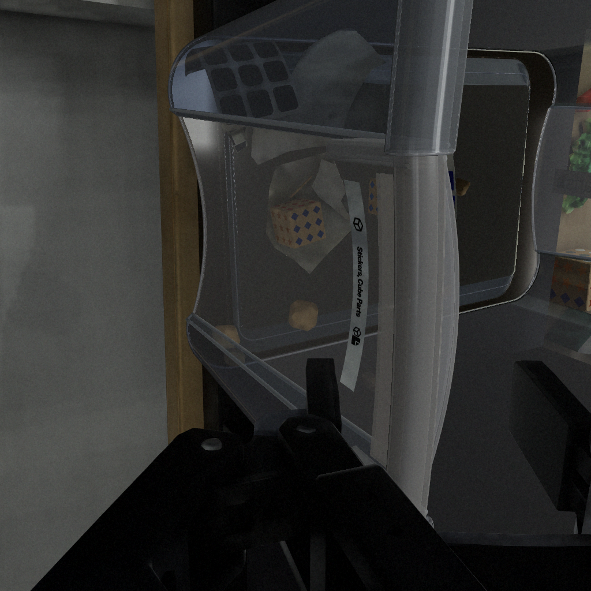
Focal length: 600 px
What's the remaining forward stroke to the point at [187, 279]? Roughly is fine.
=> Estimated 13 inches.
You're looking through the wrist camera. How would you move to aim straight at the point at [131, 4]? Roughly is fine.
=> 7 inches to the left and 6 inches up, roughly.
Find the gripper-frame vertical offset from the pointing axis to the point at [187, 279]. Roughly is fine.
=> The up/down offset of the point at [187, 279] from the tool axis, in the gripper frame, is 2 inches down.
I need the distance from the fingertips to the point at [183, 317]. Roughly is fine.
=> About 14 inches.
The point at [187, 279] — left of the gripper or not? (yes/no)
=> yes
